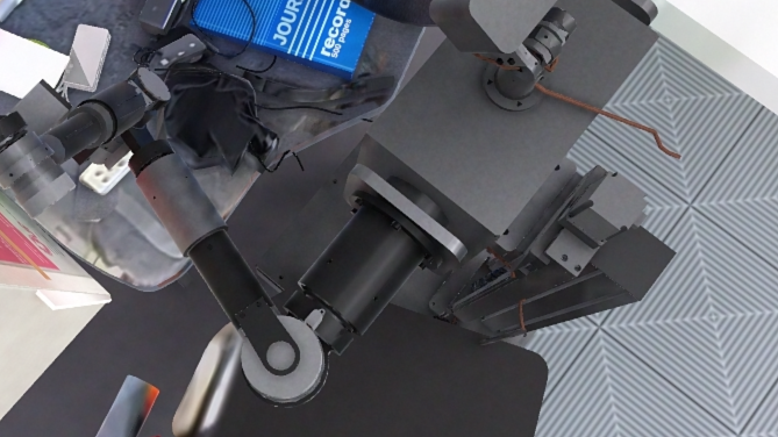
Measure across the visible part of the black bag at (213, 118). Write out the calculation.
Actual size: about 16.5 cm
Edge pixels: (157, 120), (258, 118)
Size in pixels = sqrt((258 - 157)^2 + (120 - 118)^2) = 101 px
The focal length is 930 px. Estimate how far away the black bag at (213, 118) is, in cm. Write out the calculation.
Distance = focal length * actual size / size in pixels = 930 * 16.5 / 101 = 151.9 cm
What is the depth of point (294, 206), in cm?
240.3
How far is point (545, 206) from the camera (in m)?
1.272
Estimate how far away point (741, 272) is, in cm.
233.0
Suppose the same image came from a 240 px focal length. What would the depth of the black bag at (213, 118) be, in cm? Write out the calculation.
Distance = focal length * actual size / size in pixels = 240 * 16.5 / 101 = 39.2 cm
